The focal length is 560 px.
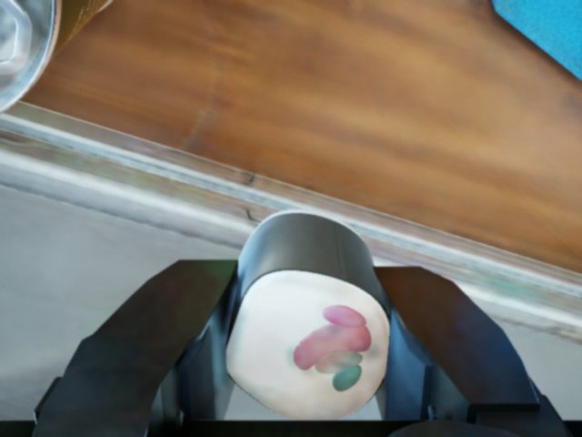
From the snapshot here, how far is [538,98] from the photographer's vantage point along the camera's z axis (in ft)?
0.682

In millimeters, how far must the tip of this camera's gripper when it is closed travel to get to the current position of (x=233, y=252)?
76

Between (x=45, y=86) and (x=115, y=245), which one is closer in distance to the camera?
(x=115, y=245)

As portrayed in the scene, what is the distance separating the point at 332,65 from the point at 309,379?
5.02 inches

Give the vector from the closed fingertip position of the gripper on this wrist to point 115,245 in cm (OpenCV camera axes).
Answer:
(-5.6, -1.1, 5.4)

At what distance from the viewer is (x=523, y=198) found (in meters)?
0.233

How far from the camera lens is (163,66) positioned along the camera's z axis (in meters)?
0.197

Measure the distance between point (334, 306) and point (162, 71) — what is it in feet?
0.436

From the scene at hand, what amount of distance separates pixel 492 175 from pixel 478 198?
1.2 centimetres

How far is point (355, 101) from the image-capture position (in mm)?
206

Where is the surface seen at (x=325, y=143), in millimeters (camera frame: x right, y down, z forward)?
(13, -29, 216)

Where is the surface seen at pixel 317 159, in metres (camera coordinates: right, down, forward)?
(0.010, -0.023, 0.220)

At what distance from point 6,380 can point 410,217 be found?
163 millimetres

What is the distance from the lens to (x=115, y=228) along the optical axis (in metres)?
0.177

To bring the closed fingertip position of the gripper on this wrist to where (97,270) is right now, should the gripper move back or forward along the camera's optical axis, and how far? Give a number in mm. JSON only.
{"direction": "forward", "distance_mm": 43}

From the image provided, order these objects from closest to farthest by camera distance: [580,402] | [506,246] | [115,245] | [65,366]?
[65,366]
[115,245]
[580,402]
[506,246]

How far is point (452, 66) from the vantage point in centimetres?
20.0

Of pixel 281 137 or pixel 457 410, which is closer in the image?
pixel 457 410

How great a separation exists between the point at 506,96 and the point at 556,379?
10.3cm

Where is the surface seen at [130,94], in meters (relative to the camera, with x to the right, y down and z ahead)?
(-0.058, -0.045, 0.202)

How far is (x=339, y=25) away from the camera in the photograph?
19.1 centimetres

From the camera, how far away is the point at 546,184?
229 mm

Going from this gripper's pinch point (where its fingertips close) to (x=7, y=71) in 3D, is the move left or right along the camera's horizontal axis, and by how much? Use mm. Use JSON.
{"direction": "left", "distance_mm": 60}

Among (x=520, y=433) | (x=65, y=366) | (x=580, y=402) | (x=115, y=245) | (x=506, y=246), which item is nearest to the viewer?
(x=520, y=433)

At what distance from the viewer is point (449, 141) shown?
0.217 meters

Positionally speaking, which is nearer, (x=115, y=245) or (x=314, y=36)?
(x=115, y=245)

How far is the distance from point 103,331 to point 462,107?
16.5 centimetres
